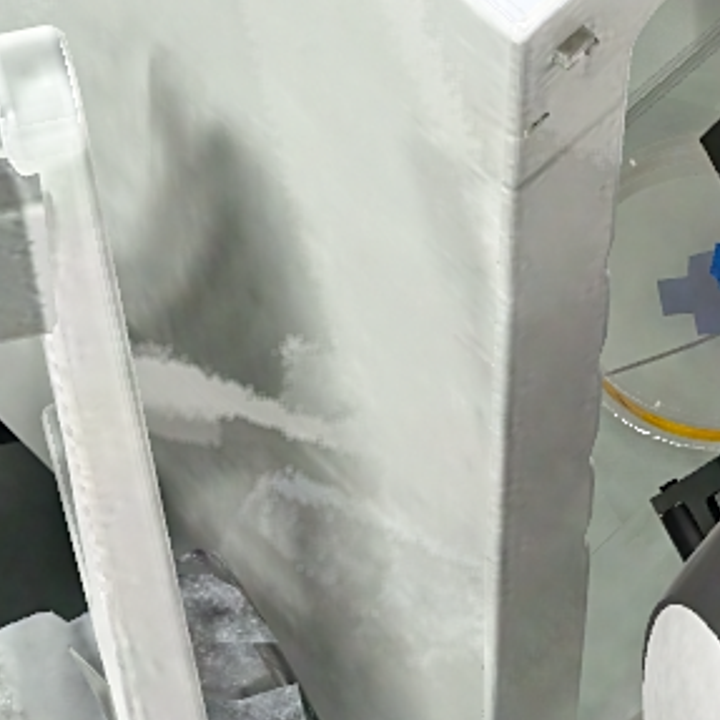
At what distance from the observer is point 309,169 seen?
1018 mm

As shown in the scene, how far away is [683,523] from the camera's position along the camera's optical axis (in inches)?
46.29

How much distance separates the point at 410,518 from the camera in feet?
3.655

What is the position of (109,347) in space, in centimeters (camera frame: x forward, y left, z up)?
(103.4, 5.4, 0.3)

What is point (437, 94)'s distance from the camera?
94.1 cm

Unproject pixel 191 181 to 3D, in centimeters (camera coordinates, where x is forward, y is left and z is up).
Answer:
(107.6, 3.8, 4.0)

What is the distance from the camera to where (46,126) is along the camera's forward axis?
38.86 inches

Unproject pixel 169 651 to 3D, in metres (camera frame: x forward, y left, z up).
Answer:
(1.106, 0.044, -0.067)

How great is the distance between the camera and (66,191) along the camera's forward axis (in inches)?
39.34

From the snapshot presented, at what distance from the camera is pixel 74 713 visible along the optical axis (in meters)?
1.229

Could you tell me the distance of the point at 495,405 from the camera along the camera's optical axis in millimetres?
1027

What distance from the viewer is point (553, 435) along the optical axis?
1063 mm
